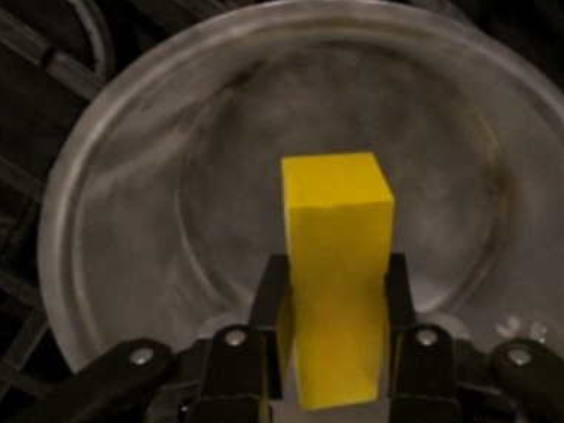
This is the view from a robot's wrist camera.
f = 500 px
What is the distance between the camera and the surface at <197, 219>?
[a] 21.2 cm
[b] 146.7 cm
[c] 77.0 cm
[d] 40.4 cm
a
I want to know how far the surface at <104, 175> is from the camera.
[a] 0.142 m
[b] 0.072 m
a
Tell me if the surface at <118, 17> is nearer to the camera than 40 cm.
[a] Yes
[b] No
a
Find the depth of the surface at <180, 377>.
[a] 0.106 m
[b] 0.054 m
a
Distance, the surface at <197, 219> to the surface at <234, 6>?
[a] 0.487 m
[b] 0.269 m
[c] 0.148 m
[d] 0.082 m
d
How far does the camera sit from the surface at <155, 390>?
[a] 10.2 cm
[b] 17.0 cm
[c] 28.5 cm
a
